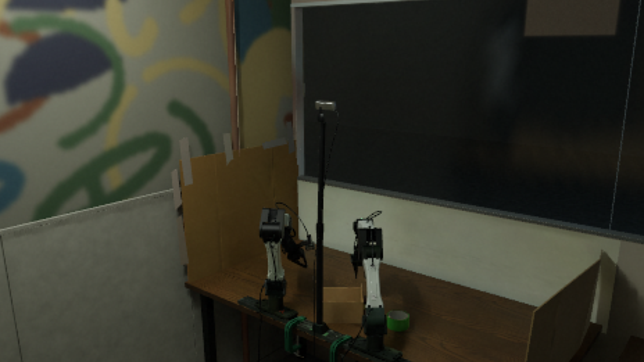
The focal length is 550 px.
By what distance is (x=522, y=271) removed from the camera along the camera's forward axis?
7.811 ft

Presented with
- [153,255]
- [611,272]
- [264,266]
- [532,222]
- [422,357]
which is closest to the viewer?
[422,357]

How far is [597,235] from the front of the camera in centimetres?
215.4

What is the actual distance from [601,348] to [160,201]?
6.510 ft

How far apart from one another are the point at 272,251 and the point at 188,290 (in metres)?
0.71

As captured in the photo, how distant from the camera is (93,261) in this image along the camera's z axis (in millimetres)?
2242

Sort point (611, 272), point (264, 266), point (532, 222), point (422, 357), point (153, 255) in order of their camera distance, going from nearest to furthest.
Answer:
point (422, 357), point (611, 272), point (532, 222), point (153, 255), point (264, 266)

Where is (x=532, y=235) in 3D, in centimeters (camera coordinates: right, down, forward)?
(89.7, 23.2, 232.5)

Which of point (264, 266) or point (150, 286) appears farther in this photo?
point (264, 266)

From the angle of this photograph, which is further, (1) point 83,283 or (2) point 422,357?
(1) point 83,283

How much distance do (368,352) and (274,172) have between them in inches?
50.84

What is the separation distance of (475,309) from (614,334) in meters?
0.54

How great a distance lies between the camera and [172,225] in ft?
8.29

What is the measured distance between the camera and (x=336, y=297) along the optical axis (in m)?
2.34

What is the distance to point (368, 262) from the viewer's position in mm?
2057

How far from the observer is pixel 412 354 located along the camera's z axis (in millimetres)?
1999

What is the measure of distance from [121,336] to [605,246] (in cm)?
206.7

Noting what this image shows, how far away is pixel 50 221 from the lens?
6.806 ft

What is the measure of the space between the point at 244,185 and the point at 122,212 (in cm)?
68.2

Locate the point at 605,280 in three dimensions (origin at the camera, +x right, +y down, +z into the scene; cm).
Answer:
(113.2, 40.0, 216.8)

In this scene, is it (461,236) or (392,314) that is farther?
(461,236)

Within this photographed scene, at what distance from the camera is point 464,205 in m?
2.52

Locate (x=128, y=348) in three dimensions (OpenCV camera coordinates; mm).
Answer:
(-871, 756, 2433)
